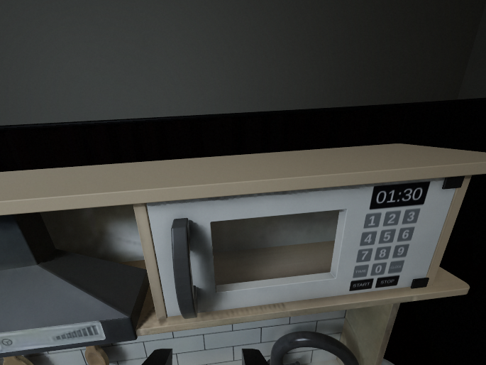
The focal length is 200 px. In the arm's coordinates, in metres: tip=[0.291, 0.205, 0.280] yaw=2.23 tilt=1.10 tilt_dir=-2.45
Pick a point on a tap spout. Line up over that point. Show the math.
Tap spout: at (340, 351)
Where the gripper would land: below the image
Error right in the image ≈ 0.170 m
Error up in the image ≈ 0.104 m
Image right, in the arm's axes = (cos(yaw), sin(yaw)) = (cos(2.23), sin(2.23)) = (-0.612, 0.790)
Image up, in the arm's axes = (-sin(yaw), cos(yaw)) = (-0.790, -0.612)
Move = error right × image right + error up × image up = 0.170 × (-0.612, 0.790) + 0.104 × (-0.790, -0.612) = (-0.186, 0.071) m
Target = tip + move = (0.291, 0.205) + (-0.186, 0.071) = (0.105, 0.276) m
Distance to move = √((-0.186)² + 0.071²) = 0.199 m
Lined up before moving (within 0.02 m)? 0.199 ≥ 0.02, so no
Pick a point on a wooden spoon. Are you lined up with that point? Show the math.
Wooden spoon: at (94, 355)
Where the gripper would land: below the image
Error right in the image ≈ -0.191 m
Error up in the image ≈ 0.118 m
Image right, in the arm's axes = (cos(yaw), sin(yaw)) = (cos(2.23), sin(2.23)) = (-0.612, 0.790)
Image up, in the arm's axes = (-sin(yaw), cos(yaw)) = (-0.790, -0.612)
Move = error right × image right + error up × image up = -0.191 × (-0.612, 0.790) + 0.118 × (-0.790, -0.612) = (0.024, -0.223) m
Target = tip + move = (0.291, 0.205) + (0.024, -0.223) = (0.315, -0.018) m
Distance to move = √(0.024² + (-0.223)²) = 0.224 m
Lined up (within 0.02 m)? 0.224 ≥ 0.02, so no
